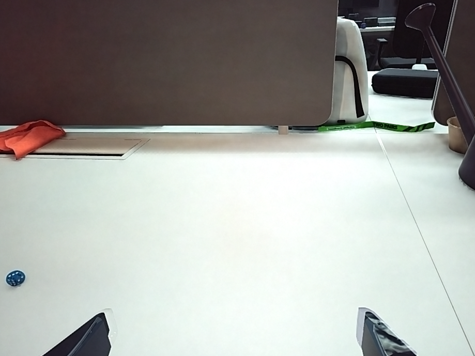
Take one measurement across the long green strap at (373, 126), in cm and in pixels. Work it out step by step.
Physical size ≈ 22.0 cm
Opposite edges: (328, 126), (434, 126)
Apparent size = 434 - 328 = 106 px
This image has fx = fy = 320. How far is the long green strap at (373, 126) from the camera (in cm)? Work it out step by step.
Depth = focal length * physical size / apparent size = 320 * 22.0 / 106 = 66.4 cm
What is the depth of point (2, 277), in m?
0.36
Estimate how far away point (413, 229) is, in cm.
40.1
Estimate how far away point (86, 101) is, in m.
0.75
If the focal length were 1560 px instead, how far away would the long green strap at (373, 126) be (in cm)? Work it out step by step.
Depth = focal length * physical size / apparent size = 1560 * 22.0 / 106 = 323.8 cm
